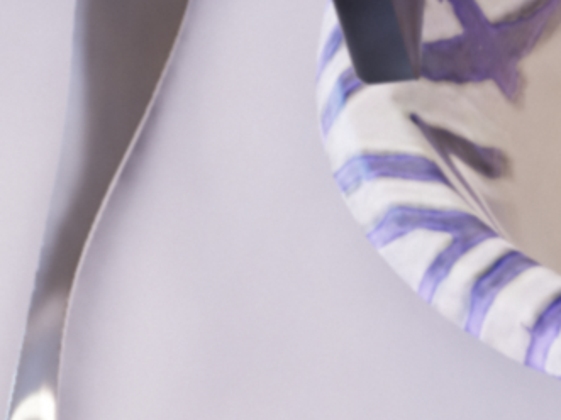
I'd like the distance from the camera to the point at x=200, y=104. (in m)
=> From the lens, the point at x=200, y=104 is about 0.802 m away.
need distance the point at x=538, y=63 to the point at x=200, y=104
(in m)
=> A straight line from the point at x=538, y=63 to the point at x=200, y=104 would be 0.055 m long.
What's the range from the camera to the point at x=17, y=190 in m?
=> The depth at the point at x=17, y=190 is 0.798 m.
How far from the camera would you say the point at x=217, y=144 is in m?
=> From the lens, the point at x=217, y=144 is about 0.796 m away.
